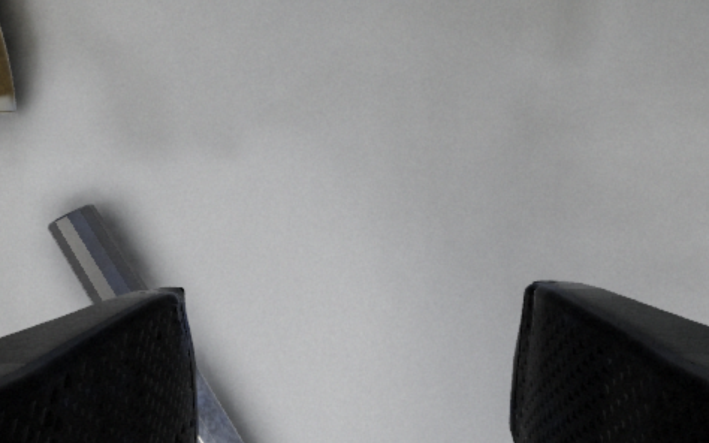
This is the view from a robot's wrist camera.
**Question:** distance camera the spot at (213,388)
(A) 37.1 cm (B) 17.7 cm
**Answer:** B

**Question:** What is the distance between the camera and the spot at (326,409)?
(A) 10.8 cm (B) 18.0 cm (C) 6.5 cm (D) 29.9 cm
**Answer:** B

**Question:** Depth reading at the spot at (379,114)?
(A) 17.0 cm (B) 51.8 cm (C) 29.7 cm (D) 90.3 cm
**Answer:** A

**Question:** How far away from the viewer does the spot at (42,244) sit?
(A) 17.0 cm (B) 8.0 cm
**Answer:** A

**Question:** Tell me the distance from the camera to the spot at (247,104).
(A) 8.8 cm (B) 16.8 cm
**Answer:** B

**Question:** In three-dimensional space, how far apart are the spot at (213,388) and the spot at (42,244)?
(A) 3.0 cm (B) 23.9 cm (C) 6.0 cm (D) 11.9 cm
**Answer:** C

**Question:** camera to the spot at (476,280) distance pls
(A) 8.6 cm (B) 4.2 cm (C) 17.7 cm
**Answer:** C

